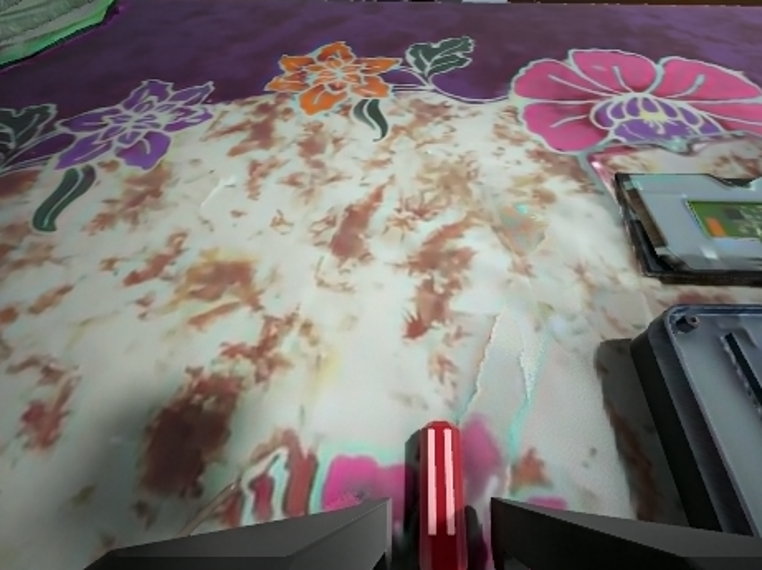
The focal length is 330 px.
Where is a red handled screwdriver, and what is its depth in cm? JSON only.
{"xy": [442, 516], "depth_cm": 9.0}
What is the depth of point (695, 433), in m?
0.095
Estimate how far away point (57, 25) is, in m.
0.282
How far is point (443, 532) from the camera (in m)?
0.088
